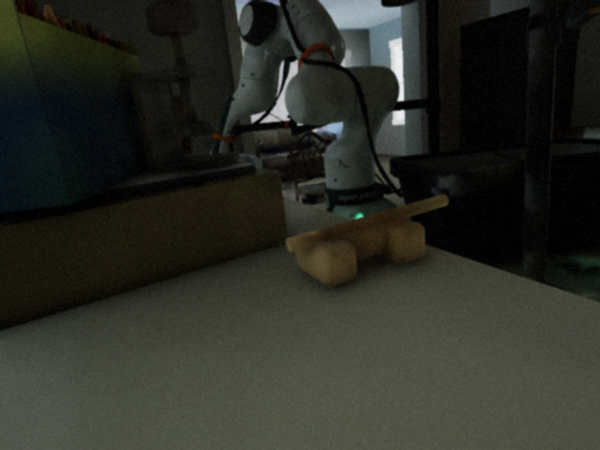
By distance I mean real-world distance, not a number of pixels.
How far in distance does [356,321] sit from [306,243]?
2.22 inches

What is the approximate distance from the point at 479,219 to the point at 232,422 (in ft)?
2.58

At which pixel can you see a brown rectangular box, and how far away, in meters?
(103, 255), 0.237 meters

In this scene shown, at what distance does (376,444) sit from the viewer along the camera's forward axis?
0.387 ft

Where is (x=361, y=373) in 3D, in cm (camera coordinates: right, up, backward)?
(2.3, -5.6, -14.9)

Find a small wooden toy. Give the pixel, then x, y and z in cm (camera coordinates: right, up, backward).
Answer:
[383,232], at (5.1, -0.4, -24.2)

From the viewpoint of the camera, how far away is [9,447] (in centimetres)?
13.3

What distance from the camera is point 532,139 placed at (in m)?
0.62

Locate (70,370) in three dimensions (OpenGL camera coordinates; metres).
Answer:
(-0.099, -0.063, -0.173)

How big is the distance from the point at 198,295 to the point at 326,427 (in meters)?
0.13

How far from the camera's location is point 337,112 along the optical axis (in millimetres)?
810

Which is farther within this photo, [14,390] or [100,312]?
[100,312]

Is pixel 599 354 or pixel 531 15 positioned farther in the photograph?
pixel 531 15

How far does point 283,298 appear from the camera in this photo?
21.6 centimetres

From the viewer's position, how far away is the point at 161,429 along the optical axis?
13.3 centimetres

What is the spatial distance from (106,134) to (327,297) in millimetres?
170

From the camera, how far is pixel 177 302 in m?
0.23

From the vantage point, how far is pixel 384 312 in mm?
190

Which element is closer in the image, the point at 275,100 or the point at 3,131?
the point at 3,131
